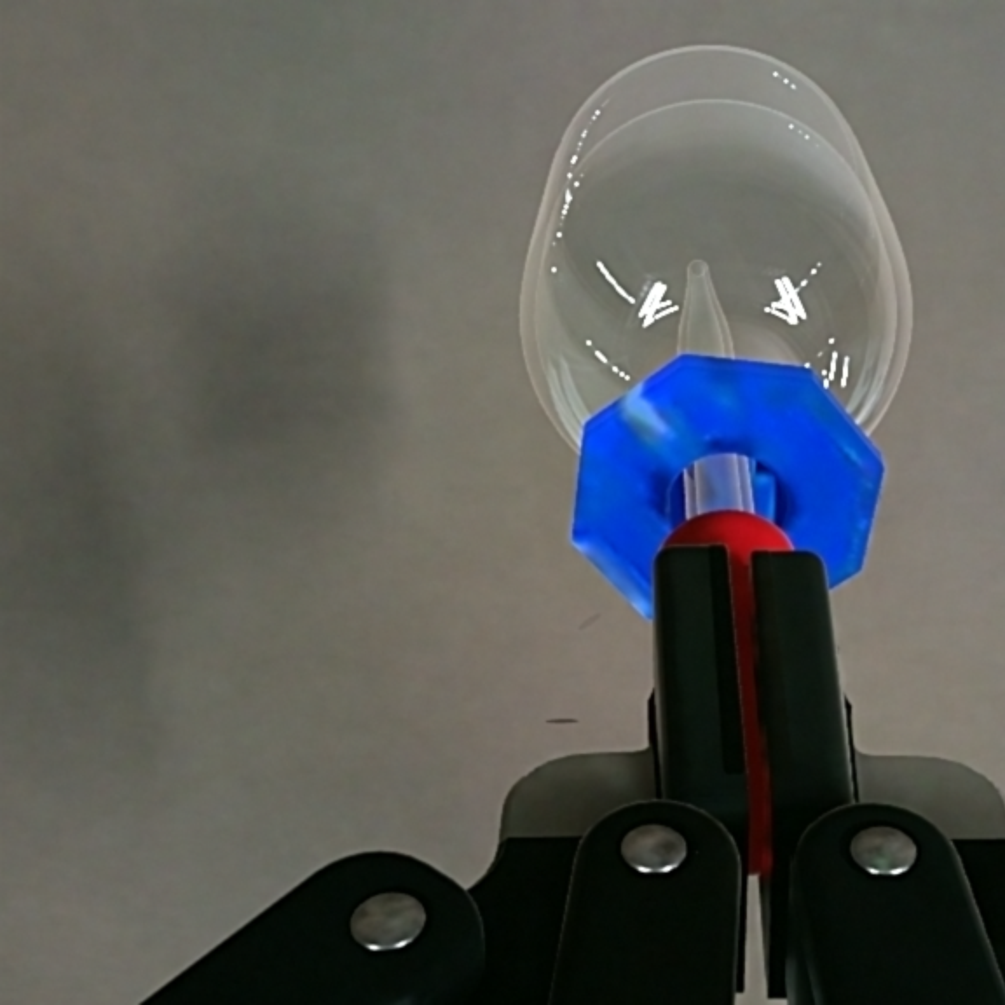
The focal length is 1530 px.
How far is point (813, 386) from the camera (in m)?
0.173
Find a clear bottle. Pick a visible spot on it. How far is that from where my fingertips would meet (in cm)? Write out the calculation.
Where the fingertips would meet: at (736, 626), depth ≈ 15.3 cm
Clear bottle: at (683, 274), depth ≈ 19.9 cm
Forward = object depth - fingertip depth = 19.9 - 15.3 = 4.6 cm
Right of the fingertips ≈ -0.5 cm
Down from the fingertips ≈ -4.2 cm
Distance = sqrt(forward^2 + right^2 + down^2) = sqrt(4.6^2 + (-0.5)^2 + (-4.2)^2) = 6.2 cm
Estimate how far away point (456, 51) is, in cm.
25.8
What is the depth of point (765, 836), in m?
0.127
